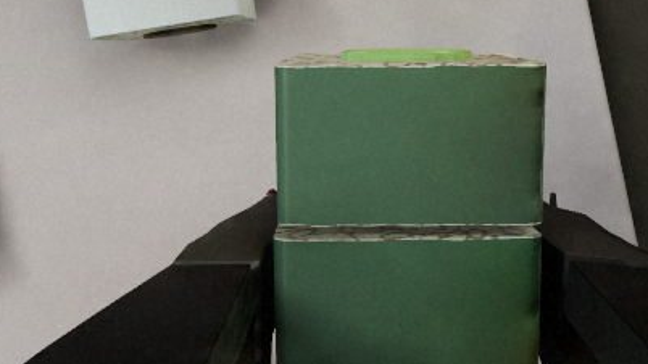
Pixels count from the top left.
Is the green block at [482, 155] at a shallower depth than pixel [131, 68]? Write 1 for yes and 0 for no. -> 1
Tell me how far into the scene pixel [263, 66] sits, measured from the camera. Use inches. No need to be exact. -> about 10 in
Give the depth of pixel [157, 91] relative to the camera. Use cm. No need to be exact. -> about 24 cm
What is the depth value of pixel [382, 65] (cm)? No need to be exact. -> about 11 cm
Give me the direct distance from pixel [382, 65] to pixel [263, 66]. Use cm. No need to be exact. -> about 13 cm
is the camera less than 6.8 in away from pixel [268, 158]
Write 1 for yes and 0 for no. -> 0
